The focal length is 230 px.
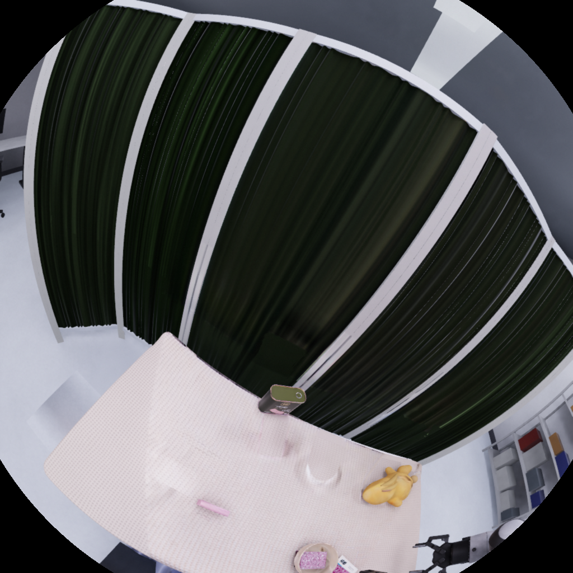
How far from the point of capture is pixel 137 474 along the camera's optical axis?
0.340 m

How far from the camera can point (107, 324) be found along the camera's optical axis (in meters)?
1.143

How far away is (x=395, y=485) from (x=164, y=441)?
70.8 centimetres

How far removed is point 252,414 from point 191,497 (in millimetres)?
327

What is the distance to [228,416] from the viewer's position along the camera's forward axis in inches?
23.46

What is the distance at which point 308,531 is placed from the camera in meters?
0.375

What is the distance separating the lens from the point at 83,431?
0.334 m

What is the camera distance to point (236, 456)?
0.506m

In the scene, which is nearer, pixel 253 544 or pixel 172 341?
pixel 253 544

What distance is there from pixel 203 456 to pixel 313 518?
0.366 metres

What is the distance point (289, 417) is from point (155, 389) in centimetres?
43.3

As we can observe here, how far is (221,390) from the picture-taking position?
0.656 meters

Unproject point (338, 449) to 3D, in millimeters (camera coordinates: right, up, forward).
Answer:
(179, -561, 645)

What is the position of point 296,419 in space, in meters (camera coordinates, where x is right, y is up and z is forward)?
(0.033, -0.447, 0.684)

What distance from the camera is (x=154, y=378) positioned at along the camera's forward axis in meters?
0.571

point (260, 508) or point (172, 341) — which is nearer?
point (260, 508)
